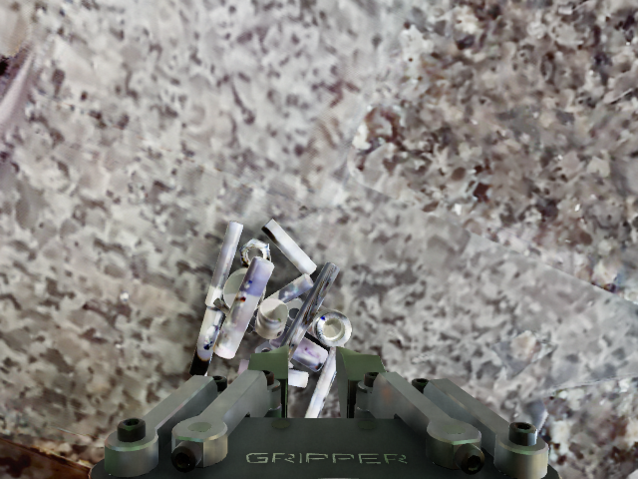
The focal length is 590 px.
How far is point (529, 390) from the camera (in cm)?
28.0
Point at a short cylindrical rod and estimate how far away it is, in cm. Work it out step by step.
Pixel: (258, 274)
Endpoints: (221, 357), (265, 258)
Span in the image = √((265 - 221)² + (357 - 258)²) = 108 px
Real span ≈ 4.6 cm
Depth = focal length × real span / span in the image = 590 × 4.6 / 108 = 25.1 cm
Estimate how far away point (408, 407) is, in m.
0.136
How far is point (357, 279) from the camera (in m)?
0.270
